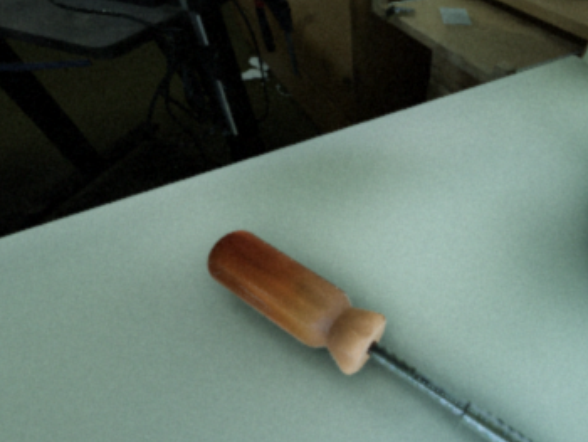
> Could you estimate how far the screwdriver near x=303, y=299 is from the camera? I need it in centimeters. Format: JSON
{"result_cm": 14}
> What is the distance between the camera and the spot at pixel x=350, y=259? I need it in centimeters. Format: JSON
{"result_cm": 19}
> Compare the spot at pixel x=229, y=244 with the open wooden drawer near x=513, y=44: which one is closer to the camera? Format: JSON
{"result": "spot at pixel x=229, y=244"}
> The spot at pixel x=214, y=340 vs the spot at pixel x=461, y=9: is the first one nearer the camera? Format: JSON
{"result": true}
